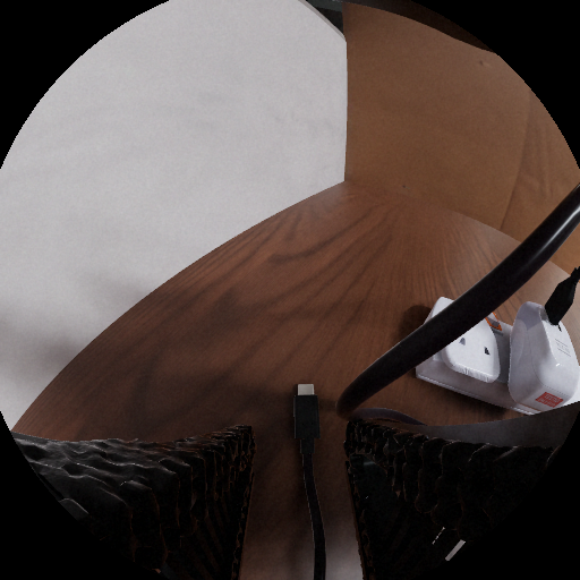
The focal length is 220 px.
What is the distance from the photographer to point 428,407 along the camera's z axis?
9.1cm

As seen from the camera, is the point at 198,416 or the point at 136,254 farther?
the point at 136,254

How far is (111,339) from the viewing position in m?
0.124

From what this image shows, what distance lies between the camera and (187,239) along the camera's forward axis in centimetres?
18.1

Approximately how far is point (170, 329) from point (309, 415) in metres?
0.109

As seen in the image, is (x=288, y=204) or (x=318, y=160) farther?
(x=318, y=160)

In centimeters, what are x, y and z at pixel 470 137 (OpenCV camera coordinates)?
(36.5, -30.8, 24.8)

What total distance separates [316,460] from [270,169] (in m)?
0.282

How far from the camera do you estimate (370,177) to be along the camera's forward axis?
42.9cm

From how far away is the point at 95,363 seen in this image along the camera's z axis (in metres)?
0.106

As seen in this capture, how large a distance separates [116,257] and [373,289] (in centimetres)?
20.4

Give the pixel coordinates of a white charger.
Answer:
(526, 340)

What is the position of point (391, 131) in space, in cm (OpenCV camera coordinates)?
(21.3, -33.2, 33.5)

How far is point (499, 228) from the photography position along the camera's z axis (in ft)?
1.053

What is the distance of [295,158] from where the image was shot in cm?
27.2

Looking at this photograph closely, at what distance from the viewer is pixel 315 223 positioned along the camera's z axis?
10.29 inches

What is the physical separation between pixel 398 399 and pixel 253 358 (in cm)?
8.6

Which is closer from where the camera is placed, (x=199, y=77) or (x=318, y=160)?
(x=199, y=77)
